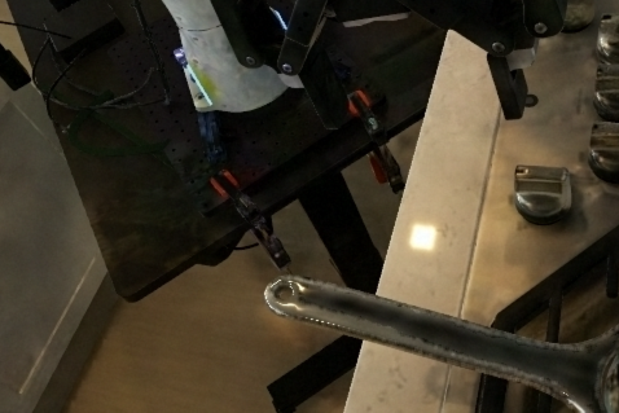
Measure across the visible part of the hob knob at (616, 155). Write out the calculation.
True span ≈ 5.0 cm
Opposite edges: (615, 183), (618, 122)
Span in pixels = √((618 − 615)² + (183 − 122)²) = 61 px
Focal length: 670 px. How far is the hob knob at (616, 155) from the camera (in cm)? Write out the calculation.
Distance from the camera = focal length × true span ÷ span in pixels = 670 × 5.0 ÷ 61 = 54.9 cm
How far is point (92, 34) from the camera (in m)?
1.187
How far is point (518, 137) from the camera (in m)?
0.597
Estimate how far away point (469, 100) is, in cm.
64.6
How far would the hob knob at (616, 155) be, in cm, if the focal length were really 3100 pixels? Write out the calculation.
Distance from the camera = focal length × true span ÷ span in pixels = 3100 × 5.0 ÷ 61 = 254.1 cm
